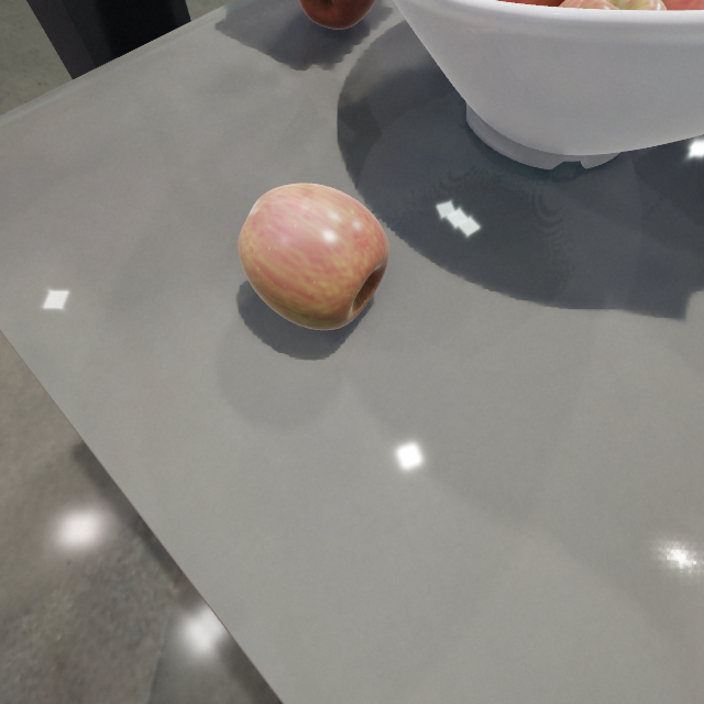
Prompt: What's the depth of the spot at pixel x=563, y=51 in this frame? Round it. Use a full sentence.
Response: The distance between the camera and the spot at pixel x=563, y=51 comes out to 0.17 m.

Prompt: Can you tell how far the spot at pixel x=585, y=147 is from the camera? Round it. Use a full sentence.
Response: The range from the camera to the spot at pixel x=585, y=147 is 0.26 m.

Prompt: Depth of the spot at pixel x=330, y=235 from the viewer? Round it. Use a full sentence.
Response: The estimated depth of the spot at pixel x=330, y=235 from the camera is 0.20 m.

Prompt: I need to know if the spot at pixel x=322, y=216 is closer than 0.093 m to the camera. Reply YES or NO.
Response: NO.

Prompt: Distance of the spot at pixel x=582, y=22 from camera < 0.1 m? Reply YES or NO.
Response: NO.

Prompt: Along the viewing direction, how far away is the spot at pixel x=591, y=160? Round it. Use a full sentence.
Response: The estimated depth of the spot at pixel x=591, y=160 from the camera is 0.31 m.

